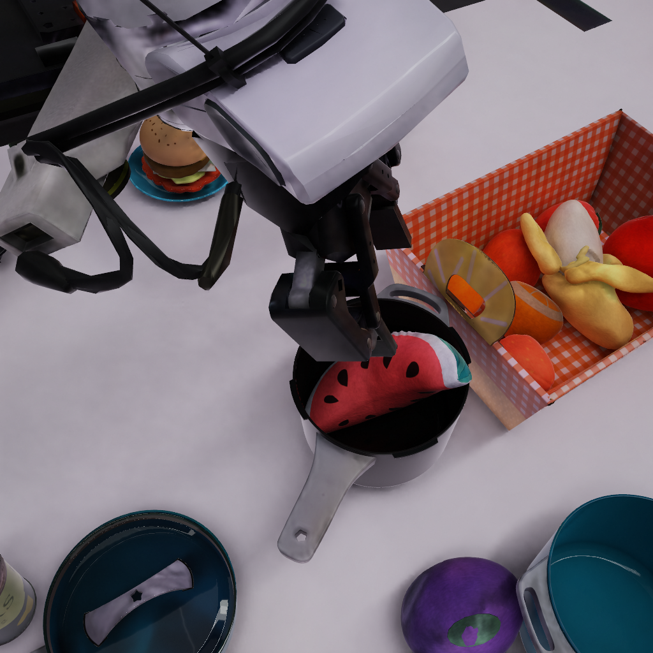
Distance from camera to the teal pan at (210, 533): does it exceed 80 cm?
=> Nope
Give me the depth of the surface at (396, 56). Roughly is fine.
=> 19 cm
The surface at (622, 137): how much farther than the surface at (337, 133)? Roughly is fine.
=> 42 cm
What's the distance from my viewpoint to the surface at (270, 97)? Roughly is fine.
=> 19 cm
Camera distance of the surface at (87, 268)? Roughly is fine.
=> 61 cm
How distant is the surface at (622, 137) from the surface at (494, 150)? Roughly is fine.
=> 14 cm
Estimate depth: the surface at (446, 159). Roughly is fine.
=> 71 cm
How far from the camera would you say the surface at (494, 150) is? Roughly is fine.
=> 72 cm
